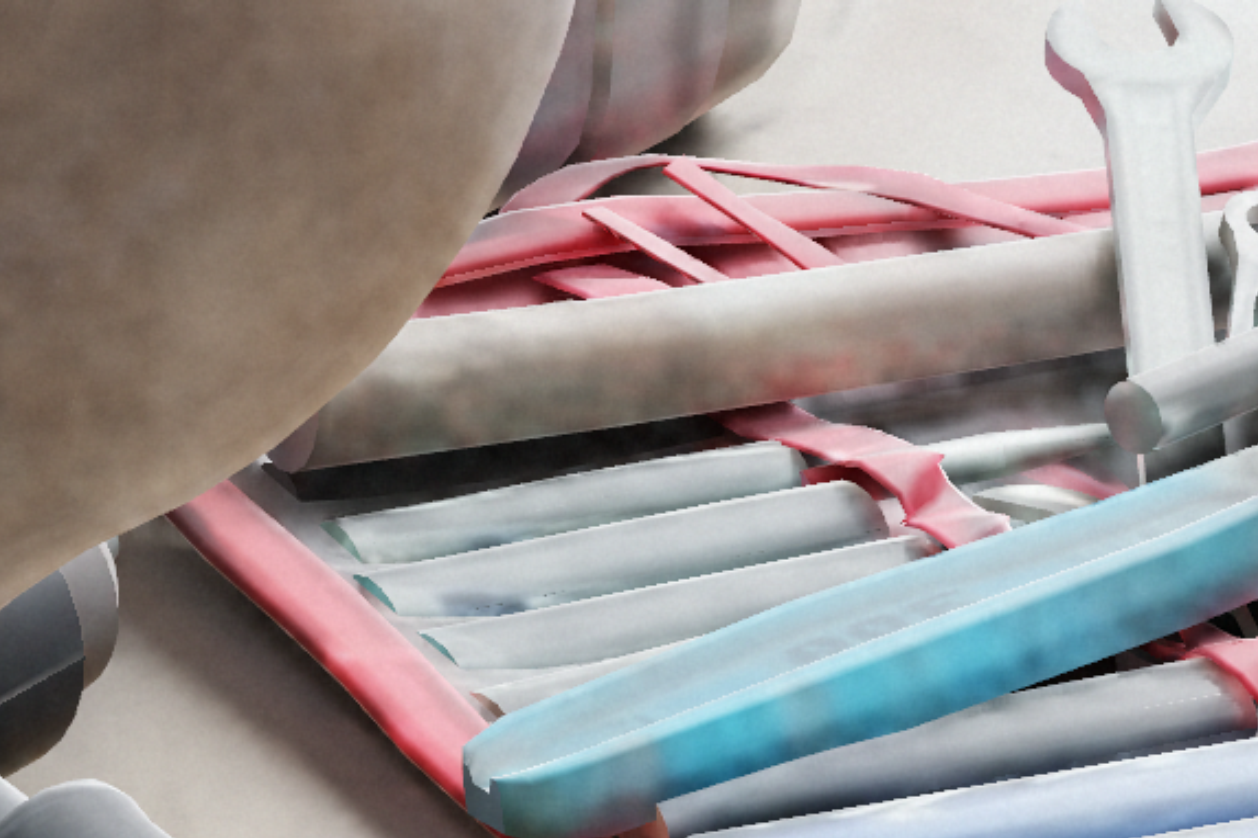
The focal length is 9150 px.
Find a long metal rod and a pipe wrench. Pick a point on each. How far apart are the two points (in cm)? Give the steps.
Long metal rod: pixel (1008, 292), depth ≈ 141.3 cm
Pipe wrench: pixel (1070, 586), depth ≈ 130.5 cm
Gap in the image plane ≈ 4.8 cm
Depth gap = 141.3 − 130.5 = 10.8 cm
Straight-line distance = √(gap in the image plane² + depth gap²) = √(4.8² + 10.8²) = 11.8 cm
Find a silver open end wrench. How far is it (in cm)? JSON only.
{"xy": [1177, 80], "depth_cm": 145.6}
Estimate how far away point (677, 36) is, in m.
1.475
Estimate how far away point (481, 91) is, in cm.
66.1
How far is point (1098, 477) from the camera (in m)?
1.401
